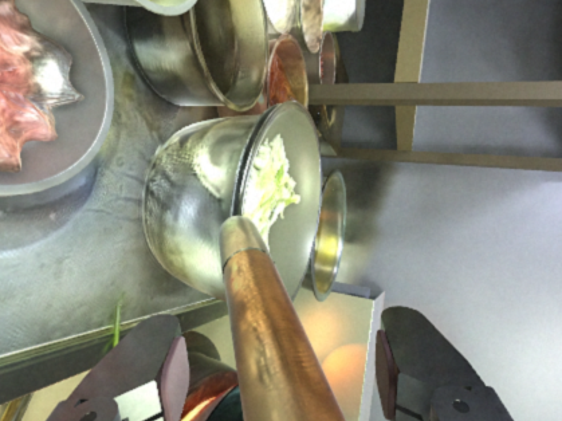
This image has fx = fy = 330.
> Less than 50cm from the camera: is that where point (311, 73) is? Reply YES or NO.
NO.
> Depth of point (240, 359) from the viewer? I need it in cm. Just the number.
12.8
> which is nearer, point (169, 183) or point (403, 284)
point (169, 183)
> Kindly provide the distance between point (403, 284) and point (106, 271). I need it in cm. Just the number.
85.5
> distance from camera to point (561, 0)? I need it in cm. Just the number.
91.7
